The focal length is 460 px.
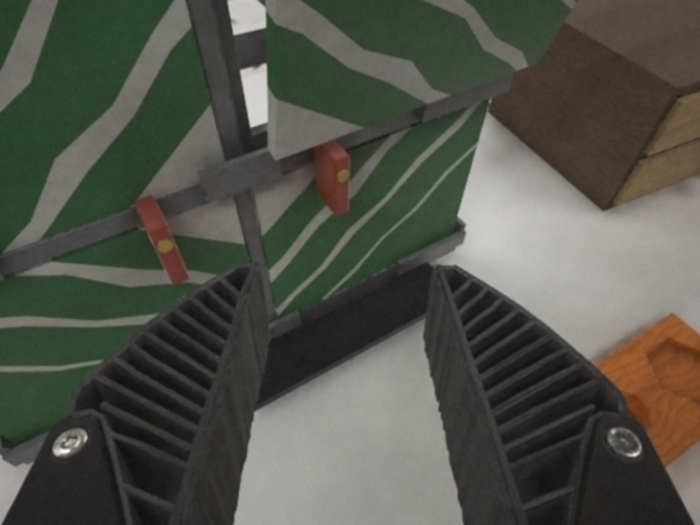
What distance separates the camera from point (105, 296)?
0.217 meters

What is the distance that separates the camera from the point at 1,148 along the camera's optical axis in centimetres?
15.2

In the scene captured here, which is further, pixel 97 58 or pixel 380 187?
pixel 380 187

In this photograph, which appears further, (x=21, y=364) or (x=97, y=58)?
(x=21, y=364)

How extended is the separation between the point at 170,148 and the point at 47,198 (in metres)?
0.048

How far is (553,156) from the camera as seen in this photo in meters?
0.458

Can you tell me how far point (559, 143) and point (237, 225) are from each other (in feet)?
1.140

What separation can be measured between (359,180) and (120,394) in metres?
0.196

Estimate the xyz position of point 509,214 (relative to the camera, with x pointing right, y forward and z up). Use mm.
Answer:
(145, 422, 44)

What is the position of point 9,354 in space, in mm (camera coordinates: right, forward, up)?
(-155, 209, -42)

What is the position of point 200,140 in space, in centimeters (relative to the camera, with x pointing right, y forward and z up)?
(-6.1, 18.9, 5.0)

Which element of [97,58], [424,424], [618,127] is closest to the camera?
[97,58]

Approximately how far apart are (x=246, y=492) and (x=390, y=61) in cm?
24.5

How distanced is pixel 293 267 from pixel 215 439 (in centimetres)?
20.6

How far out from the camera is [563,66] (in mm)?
412

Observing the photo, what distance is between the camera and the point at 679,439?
277mm

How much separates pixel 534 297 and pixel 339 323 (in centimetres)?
15.6

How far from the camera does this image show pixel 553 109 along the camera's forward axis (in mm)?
439

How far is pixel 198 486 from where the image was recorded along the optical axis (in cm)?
6.8

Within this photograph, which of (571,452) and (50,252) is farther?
(50,252)

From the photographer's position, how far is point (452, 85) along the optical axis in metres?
0.214

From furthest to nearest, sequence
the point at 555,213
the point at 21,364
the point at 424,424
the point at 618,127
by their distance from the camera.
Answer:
the point at 555,213 → the point at 618,127 → the point at 424,424 → the point at 21,364

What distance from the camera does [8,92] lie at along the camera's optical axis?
0.142 m
